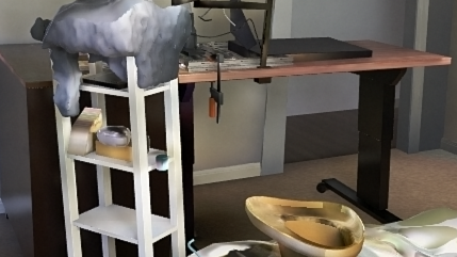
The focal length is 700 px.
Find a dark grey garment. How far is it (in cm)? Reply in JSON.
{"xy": [121, 23], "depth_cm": 176.4}
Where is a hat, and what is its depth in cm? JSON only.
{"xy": [300, 225], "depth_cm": 183.0}
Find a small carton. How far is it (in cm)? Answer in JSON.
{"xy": [86, 139], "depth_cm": 206.2}
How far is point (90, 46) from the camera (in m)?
1.830
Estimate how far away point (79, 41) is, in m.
1.841
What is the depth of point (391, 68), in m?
2.864
